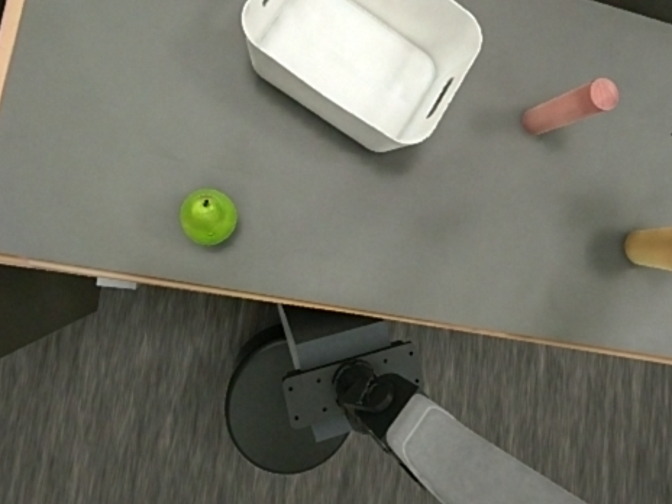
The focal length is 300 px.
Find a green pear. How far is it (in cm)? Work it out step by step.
Location: (203, 220)
Endpoints: (208, 189), (208, 244)
Apparent size = 244 - 189 = 55 px
Actual size ≈ 6.9 cm
Distance = focal length · actual size / apparent size = 300 · 6.9 / 55 = 37.6 cm
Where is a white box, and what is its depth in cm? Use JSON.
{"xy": [362, 0], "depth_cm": 46.3}
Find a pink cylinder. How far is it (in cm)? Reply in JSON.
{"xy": [559, 112], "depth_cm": 44.1}
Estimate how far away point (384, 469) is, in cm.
122.1
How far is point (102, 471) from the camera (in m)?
1.086
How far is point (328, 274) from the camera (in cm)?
44.3
